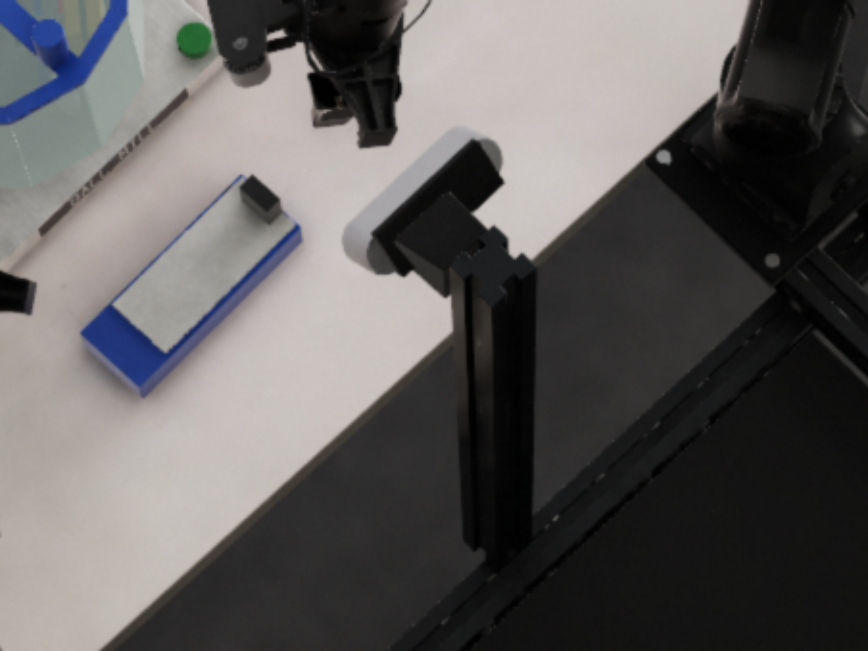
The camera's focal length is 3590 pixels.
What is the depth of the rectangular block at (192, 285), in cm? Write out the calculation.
True size ≈ 14.6 cm
Opposite edges: (108, 368), (280, 200)
Size in the image = sqrt((280 - 108)^2 + (368 - 200)^2) = 240 px
Depth = focal length * true size / size in the image = 3590 * 14.6 / 240 = 218.4 cm
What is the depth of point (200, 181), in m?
2.241
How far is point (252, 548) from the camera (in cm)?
294.4
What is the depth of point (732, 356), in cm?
220.9
